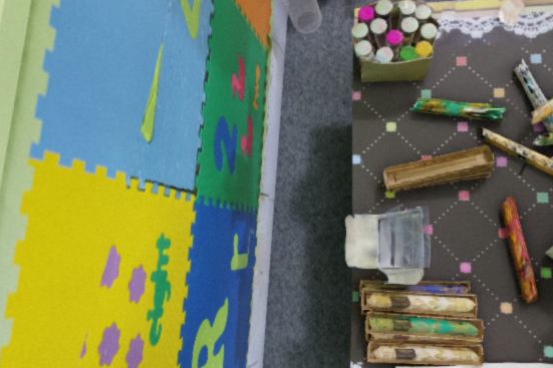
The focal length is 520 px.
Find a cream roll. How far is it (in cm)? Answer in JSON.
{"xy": [384, 354], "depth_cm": 67.8}
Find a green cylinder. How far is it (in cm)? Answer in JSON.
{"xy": [433, 327], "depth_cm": 65.7}
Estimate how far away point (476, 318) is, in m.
0.665
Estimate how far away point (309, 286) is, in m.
0.989
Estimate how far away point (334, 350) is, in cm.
95.6
